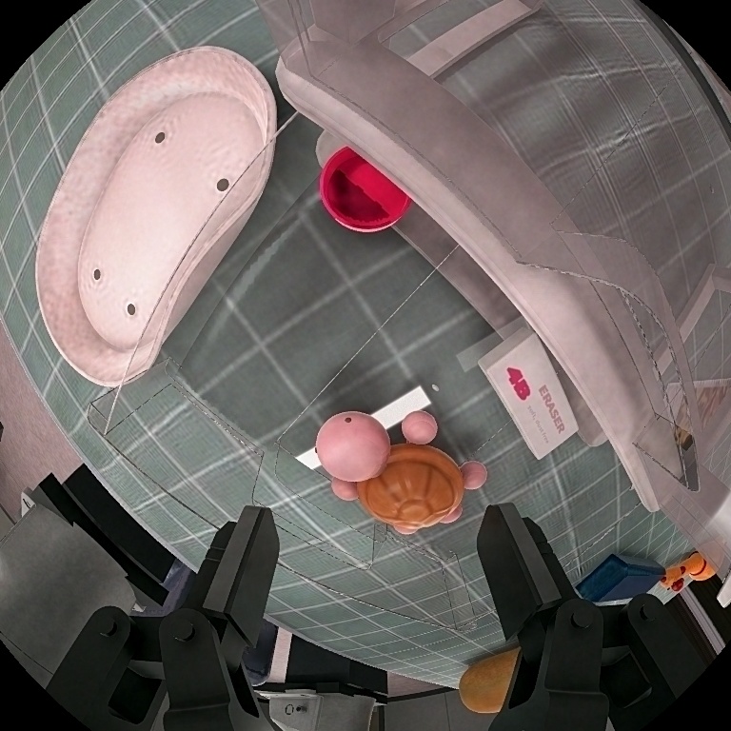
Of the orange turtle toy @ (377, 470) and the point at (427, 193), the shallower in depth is the point at (427, 193).
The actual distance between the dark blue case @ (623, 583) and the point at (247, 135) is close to 44.7 cm.
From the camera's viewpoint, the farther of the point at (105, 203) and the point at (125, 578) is the point at (125, 578).
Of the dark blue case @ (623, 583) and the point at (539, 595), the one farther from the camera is the dark blue case @ (623, 583).
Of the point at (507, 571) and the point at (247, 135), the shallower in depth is the point at (507, 571).
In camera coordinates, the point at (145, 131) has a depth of 9.4 cm.
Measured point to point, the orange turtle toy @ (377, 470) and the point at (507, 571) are 6.6 cm apart.
